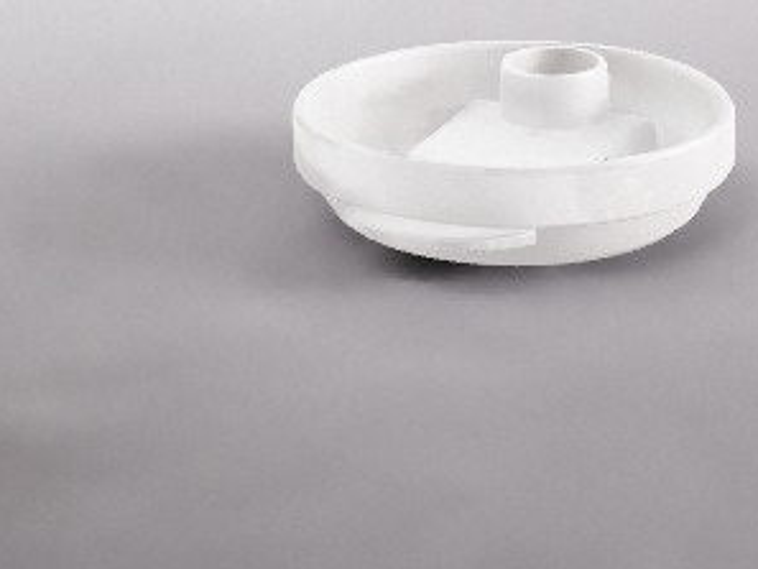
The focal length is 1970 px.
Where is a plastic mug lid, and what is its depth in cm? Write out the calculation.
Pixel: (463, 195)
Edges: (294, 153), (734, 153)
Size in the image = 734 − 294 = 440 px
Real size ≈ 8.3 cm
Distance from the camera = focal length × real size / size in the image = 1970 × 8.3 / 440 = 37.2 cm
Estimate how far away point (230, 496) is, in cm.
28.2
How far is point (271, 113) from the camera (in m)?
0.447
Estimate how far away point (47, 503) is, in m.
0.278
